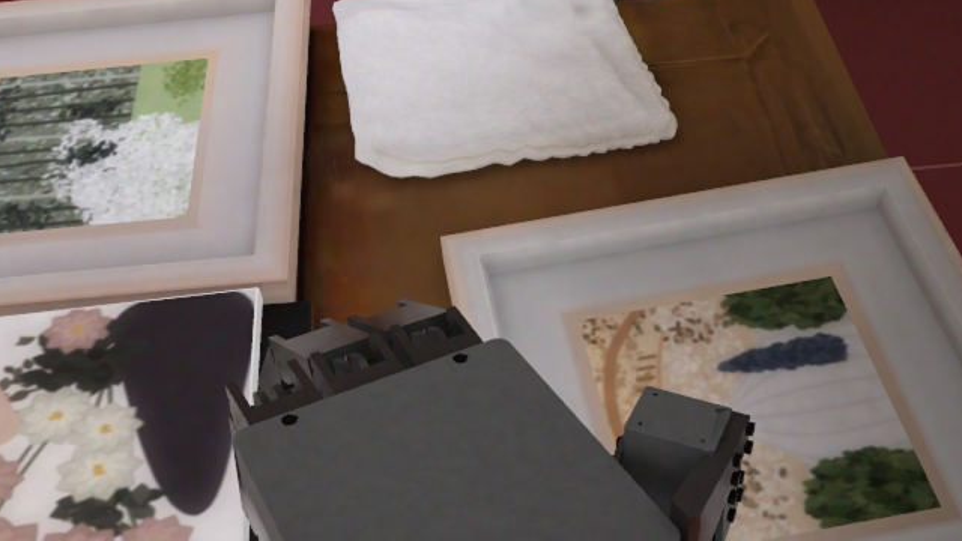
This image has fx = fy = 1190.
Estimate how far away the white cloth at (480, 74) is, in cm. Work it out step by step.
True size ≈ 18.5 cm
Endpoints: (347, 93), (637, 52)
Size in the image = sqrt((637 - 347)^2 + (93 - 52)^2) = 293 px
Distance from the camera = focal length * true size / size in the image = 1190 * 18.5 / 293 = 75.1 cm
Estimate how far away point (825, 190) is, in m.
0.639
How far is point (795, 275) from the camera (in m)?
0.620
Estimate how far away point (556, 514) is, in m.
0.325
